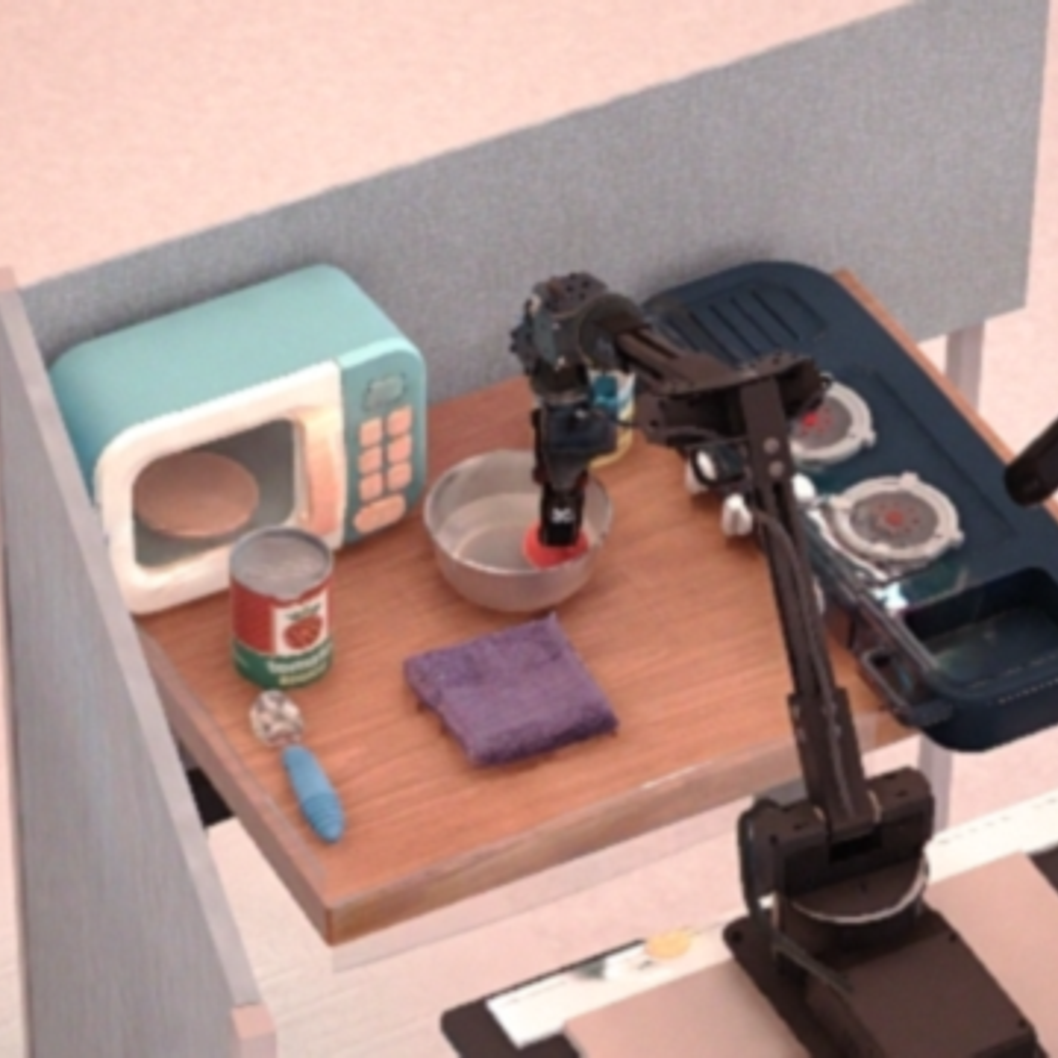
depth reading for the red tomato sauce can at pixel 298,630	410 cm
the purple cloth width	10 cm
